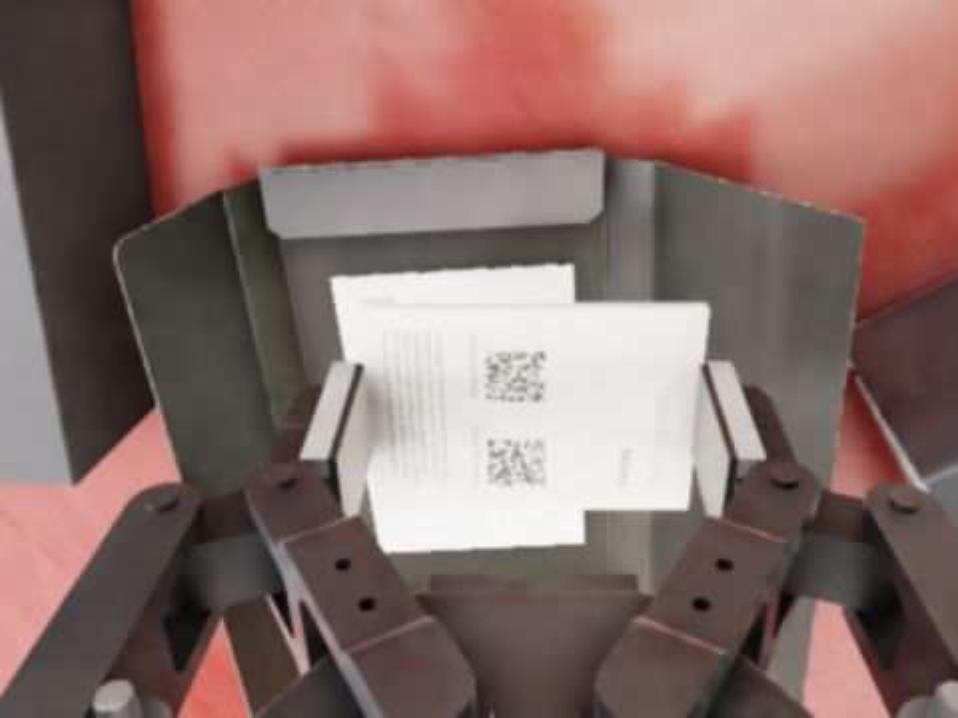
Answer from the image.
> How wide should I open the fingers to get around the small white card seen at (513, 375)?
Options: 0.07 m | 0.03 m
0.07 m
